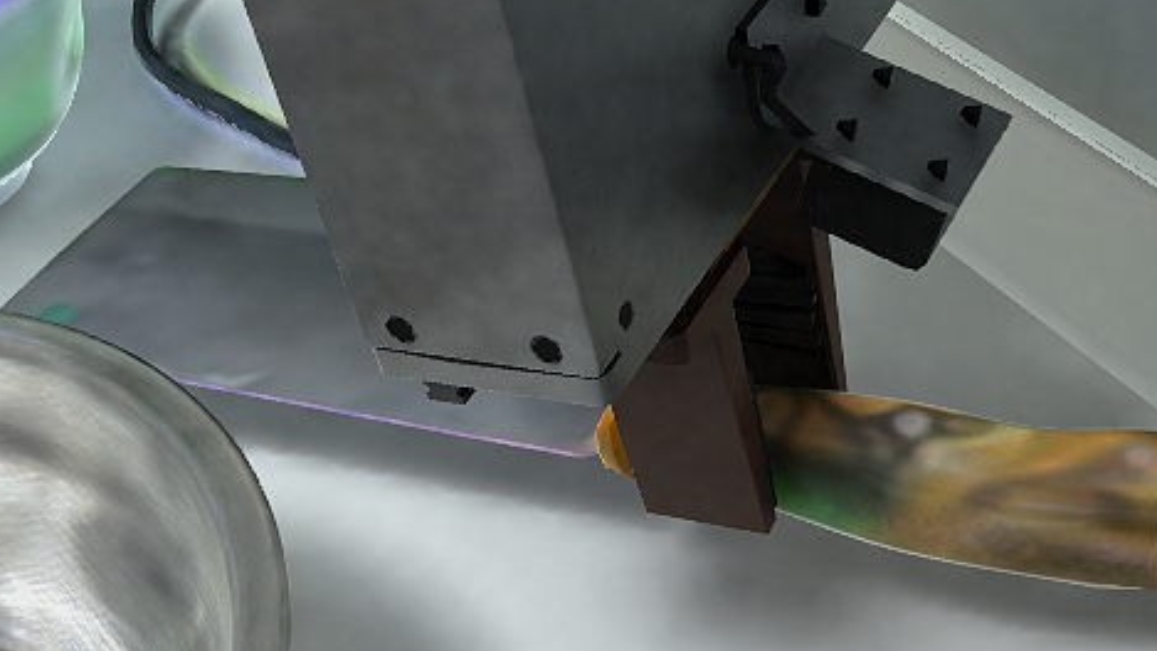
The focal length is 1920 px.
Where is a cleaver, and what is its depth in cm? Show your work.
Location: (881, 457)
Edge pixels: (1011, 574), (1029, 426)
Apparent size = √((1029 − 1011)² + (574 − 426)²) = 149 px
Real size ≈ 2.8 cm
Depth = focal length × real size ÷ apparent size = 1920 × 2.8 ÷ 149 = 36.1 cm
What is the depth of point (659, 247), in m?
0.295
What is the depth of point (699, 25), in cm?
29.4
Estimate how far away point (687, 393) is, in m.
0.351
